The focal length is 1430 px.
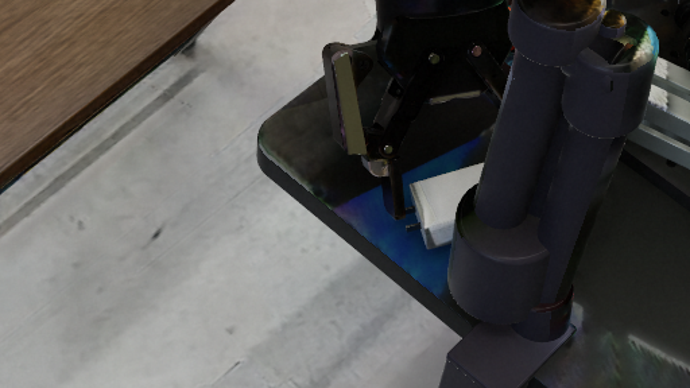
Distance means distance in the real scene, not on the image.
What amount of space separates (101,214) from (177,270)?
0.119m

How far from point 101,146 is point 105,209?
0.094 meters

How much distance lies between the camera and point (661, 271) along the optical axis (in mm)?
859

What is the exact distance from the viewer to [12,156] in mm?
877

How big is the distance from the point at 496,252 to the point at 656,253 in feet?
0.515

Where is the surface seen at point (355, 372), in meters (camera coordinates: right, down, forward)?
(0.011, 0.200, 1.600)

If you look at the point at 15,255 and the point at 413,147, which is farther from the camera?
the point at 15,255

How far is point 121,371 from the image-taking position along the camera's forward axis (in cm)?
158.3

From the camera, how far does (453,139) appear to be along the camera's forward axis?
35.43 inches

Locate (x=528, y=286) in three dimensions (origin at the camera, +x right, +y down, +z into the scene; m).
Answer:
(0.099, 0.050, 0.771)

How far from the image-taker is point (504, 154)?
71.0 cm

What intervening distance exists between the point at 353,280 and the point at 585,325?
845 mm

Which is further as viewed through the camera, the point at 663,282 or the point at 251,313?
the point at 251,313

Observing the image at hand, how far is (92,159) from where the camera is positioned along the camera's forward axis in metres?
1.743

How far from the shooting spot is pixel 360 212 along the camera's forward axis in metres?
0.864

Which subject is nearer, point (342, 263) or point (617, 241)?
point (617, 241)

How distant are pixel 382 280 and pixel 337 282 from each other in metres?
0.052

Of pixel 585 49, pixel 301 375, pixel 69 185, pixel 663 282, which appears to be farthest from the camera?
pixel 69 185

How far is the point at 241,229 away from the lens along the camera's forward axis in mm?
1699

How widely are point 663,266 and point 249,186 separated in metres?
0.927

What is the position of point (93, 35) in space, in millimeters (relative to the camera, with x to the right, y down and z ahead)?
(-165, -104, 936)

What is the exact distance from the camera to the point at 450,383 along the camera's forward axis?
32.40 inches

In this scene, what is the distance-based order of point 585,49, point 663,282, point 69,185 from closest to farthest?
1. point 585,49
2. point 663,282
3. point 69,185
